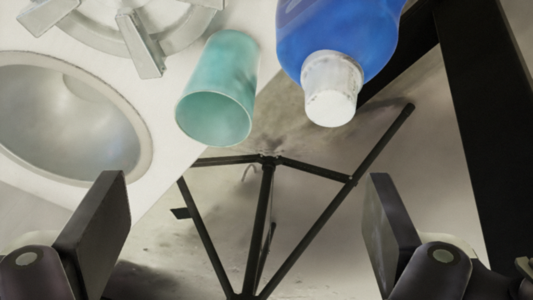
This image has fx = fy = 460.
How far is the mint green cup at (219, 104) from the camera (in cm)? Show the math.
Actual span ~ 7.6 cm
Endpoints: (200, 143), (252, 39)
Span in the image = sqrt((252 - 200)**2 + (143 - 39)**2) = 116 px
Distance = focal length * actual span / span in the image = 460 * 7.6 / 116 = 30.1 cm
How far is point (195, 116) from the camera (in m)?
0.29
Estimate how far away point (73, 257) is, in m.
0.11
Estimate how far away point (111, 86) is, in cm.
35.4
